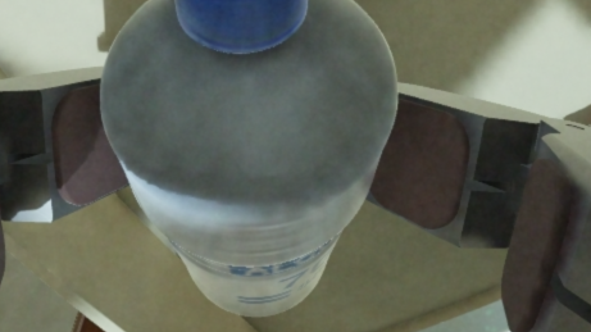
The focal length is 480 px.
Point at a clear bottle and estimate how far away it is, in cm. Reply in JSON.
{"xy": [236, 221], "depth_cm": 9.0}
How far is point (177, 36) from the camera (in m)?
0.09
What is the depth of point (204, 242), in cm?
10.6
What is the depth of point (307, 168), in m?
0.09
